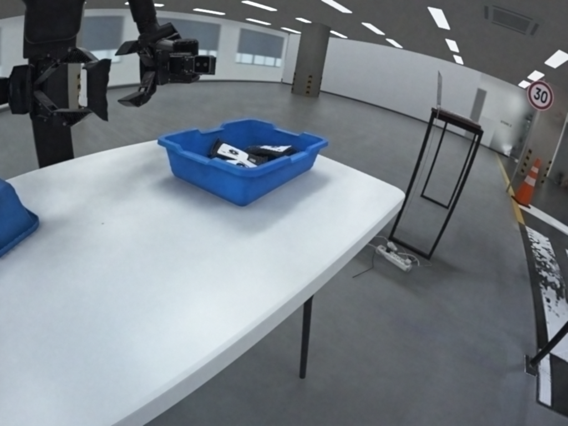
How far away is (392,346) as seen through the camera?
1098mm

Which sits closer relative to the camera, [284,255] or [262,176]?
[284,255]

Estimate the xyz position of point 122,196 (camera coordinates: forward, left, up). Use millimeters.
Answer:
(429, 283, 29)

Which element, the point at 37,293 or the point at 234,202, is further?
the point at 234,202

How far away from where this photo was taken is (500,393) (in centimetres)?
82.9

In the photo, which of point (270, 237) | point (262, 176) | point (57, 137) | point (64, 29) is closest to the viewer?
point (270, 237)

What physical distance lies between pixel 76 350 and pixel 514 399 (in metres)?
1.626

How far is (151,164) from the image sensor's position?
1.836 feet

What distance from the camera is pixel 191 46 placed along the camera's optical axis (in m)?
0.615

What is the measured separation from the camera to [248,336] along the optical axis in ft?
0.846

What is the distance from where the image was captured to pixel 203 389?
0.831 meters

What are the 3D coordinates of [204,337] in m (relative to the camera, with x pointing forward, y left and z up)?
(0.240, 0.076, -0.119)

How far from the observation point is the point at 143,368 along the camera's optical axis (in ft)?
0.642

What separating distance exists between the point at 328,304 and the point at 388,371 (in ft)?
1.455

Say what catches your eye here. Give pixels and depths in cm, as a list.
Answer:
- black packet [90, 86]: 28.8 cm
- high desk [459, 122]: 133.0 cm
- blue bin [222, 175]: 43.3 cm
- power strip [400, 262]: 160.3 cm

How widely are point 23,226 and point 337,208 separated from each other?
21.26 inches

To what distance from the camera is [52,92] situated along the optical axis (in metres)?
0.642

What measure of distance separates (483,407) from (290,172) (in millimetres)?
1301
